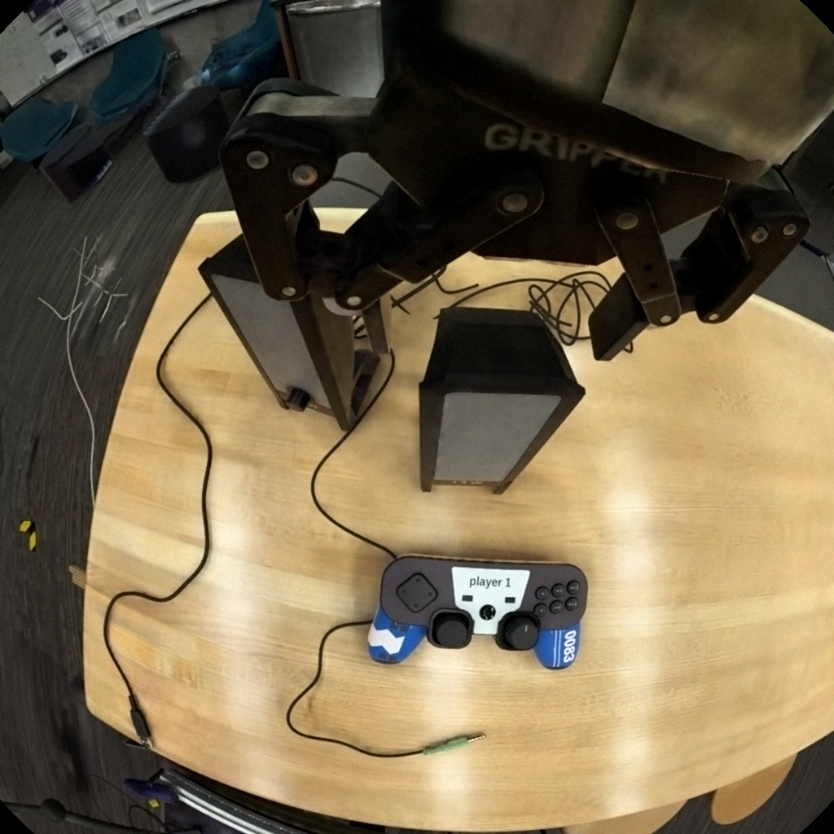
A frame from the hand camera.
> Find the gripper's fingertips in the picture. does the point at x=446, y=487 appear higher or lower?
Lower
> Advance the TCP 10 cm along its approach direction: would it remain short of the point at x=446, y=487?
Yep
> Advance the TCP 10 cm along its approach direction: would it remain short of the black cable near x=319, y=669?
Yep
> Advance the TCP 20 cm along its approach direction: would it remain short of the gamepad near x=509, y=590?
Nope
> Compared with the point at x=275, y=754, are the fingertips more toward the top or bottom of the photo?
Top
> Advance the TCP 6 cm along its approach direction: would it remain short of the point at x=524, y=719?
Yep
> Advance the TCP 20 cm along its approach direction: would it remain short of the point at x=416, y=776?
Nope
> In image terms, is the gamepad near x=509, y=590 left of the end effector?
Nope
